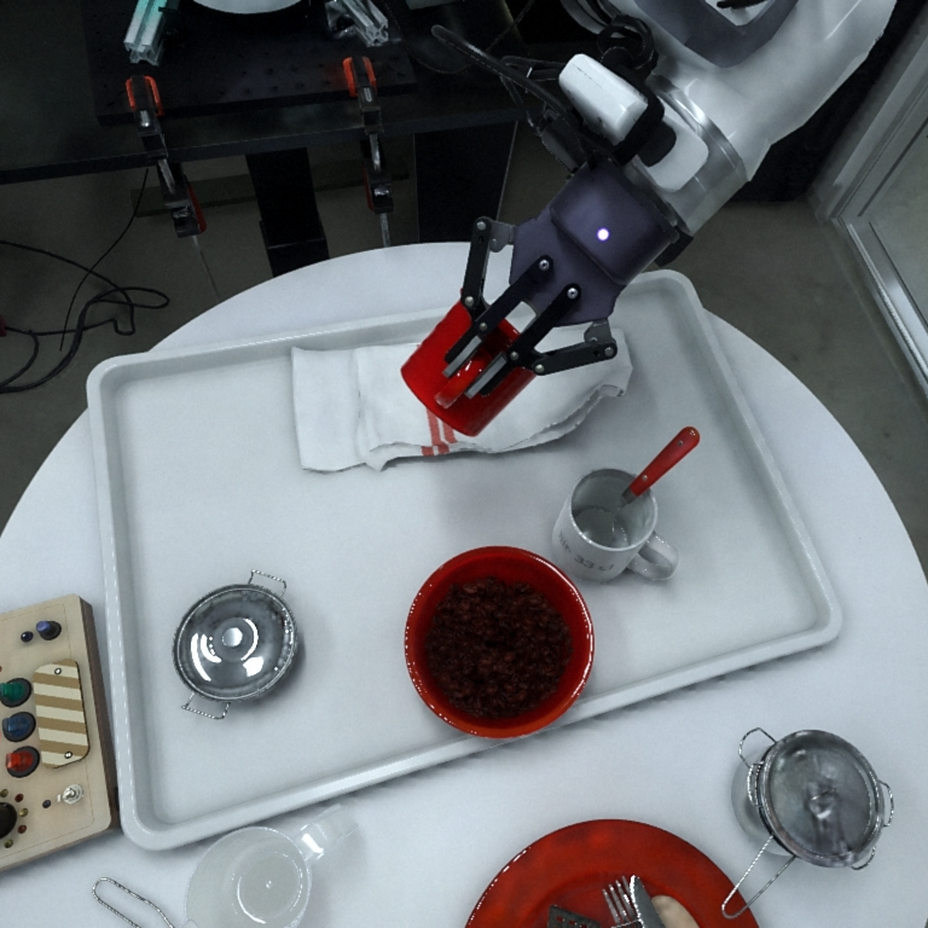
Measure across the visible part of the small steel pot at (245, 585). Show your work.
Actual size ≈ 10.2 cm
Opposite edges: (205, 594), (262, 695)
Size in the image = √((262 − 205)² + (695 − 594)²) = 116 px
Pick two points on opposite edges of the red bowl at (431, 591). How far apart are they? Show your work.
Actual size ≈ 16.2 cm
Opposite edges: (499, 546), (499, 738)
Size in the image = 738 − 546 = 192 px
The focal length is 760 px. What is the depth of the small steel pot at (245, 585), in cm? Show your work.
Distance = focal length × actual size ÷ size in the image = 760 × 10.2 ÷ 116 = 66.8 cm
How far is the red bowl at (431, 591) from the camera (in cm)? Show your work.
Distance = focal length × actual size ÷ size in the image = 760 × 16.2 ÷ 192 = 64.1 cm
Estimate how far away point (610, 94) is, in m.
0.405
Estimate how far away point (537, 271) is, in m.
0.488
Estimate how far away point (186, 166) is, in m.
1.829
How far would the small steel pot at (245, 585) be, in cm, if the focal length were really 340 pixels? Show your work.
Distance = focal length × actual size ÷ size in the image = 340 × 10.2 ÷ 116 = 29.9 cm
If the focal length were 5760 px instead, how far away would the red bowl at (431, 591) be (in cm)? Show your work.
Distance = focal length × actual size ÷ size in the image = 5760 × 16.2 ÷ 192 = 486.0 cm
